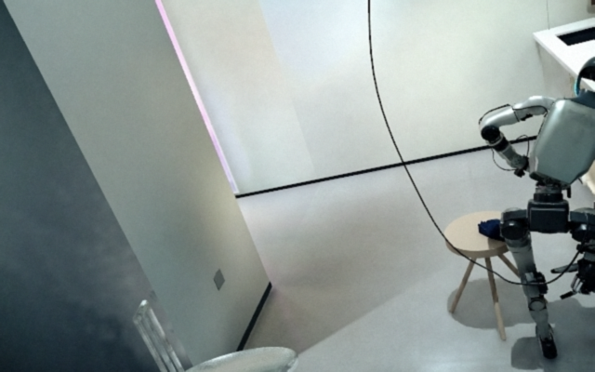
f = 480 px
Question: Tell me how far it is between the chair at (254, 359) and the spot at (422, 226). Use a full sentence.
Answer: The distance separating the chair at (254, 359) and the spot at (422, 226) is roughly 1.64 m.

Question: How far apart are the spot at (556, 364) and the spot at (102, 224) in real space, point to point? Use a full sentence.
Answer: The distance of the spot at (556, 364) from the spot at (102, 224) is about 1.98 m.

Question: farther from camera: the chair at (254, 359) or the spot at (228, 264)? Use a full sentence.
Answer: Comparing how far the chair at (254, 359) and the spot at (228, 264) are from the camera, the farther is the spot at (228, 264).

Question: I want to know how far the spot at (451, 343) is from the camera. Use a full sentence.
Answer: In this image, the depth of the spot at (451, 343) is roughly 2.29 m.

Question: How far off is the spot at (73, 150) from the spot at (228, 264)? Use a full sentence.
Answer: The distance separating the spot at (228, 264) and the spot at (73, 150) is roughly 1.15 m.

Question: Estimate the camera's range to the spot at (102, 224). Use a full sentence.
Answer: The distance from the camera to the spot at (102, 224) is 2.04 m.

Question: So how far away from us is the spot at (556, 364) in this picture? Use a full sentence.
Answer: Relative to the camera, the spot at (556, 364) sits at a depth of 2.01 m.

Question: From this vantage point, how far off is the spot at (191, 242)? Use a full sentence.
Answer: The range from the camera to the spot at (191, 242) is 2.47 m.

